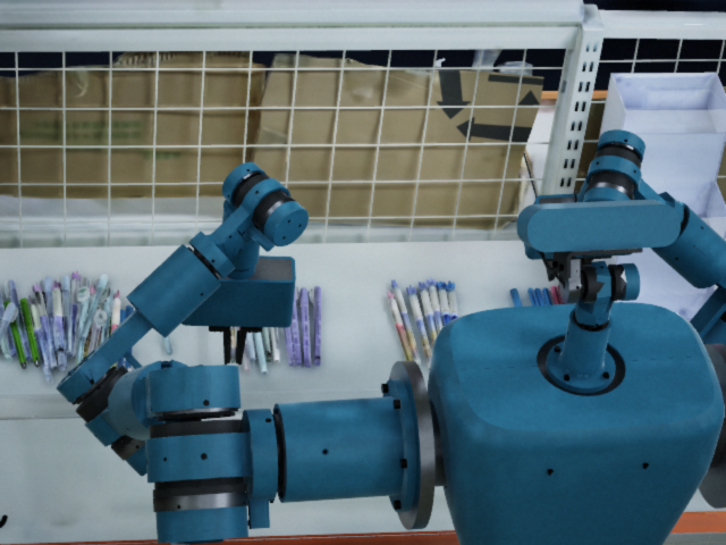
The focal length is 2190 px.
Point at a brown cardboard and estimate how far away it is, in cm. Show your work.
Position in the image: (404, 85)
Endpoints: (387, 87), (429, 87)
Size in pixels = 429 - 387 = 42 px
Physical size ≈ 5.9 cm
Distance from the camera = focal length · physical size / size in pixels = 2190 · 5.9 / 42 = 307.6 cm
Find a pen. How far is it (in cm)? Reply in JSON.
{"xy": [32, 312], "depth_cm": 293.2}
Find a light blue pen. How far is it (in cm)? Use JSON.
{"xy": [102, 284], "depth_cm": 298.2}
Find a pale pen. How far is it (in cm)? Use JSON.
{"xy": [64, 283], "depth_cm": 297.7}
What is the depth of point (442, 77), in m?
2.959
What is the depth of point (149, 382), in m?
2.239
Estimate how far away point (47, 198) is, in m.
3.026
